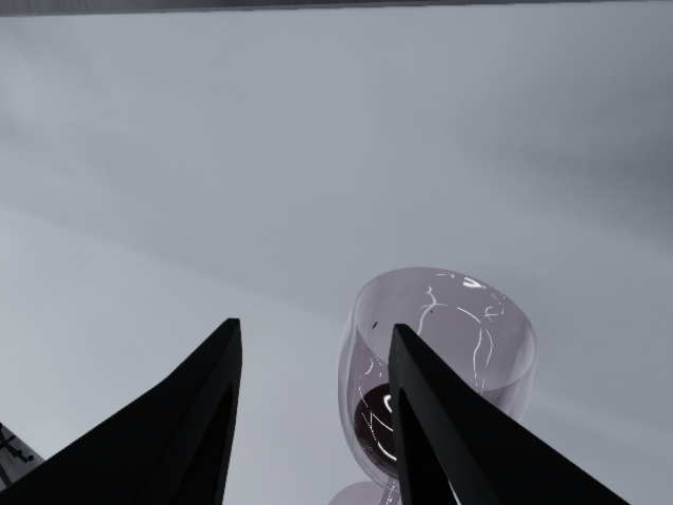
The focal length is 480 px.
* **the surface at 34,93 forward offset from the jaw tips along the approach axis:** 28 centimeters
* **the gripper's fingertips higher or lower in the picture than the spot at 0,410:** higher
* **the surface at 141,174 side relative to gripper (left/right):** left
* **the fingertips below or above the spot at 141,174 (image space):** below
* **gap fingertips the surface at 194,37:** 20 centimeters
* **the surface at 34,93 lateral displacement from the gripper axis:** left by 22 centimeters
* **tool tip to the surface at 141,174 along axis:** 22 centimeters
